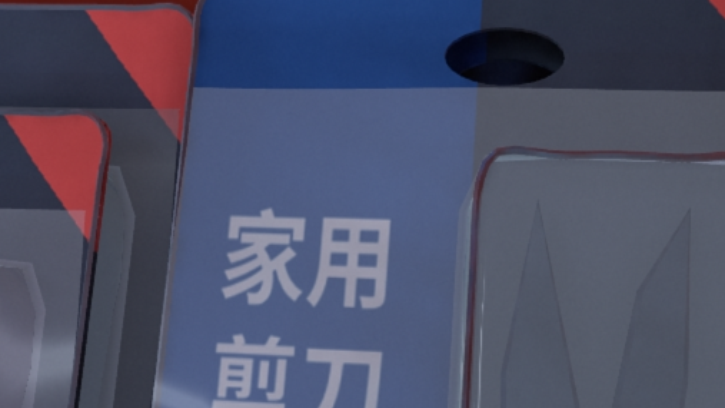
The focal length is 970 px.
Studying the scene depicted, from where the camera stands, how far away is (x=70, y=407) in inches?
5.65

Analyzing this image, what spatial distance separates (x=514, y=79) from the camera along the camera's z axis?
0.556 feet

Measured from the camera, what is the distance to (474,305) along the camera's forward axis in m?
0.127

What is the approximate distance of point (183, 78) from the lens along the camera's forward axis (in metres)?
0.168

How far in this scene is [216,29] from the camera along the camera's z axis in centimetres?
15.5

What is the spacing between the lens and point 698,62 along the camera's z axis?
0.139m
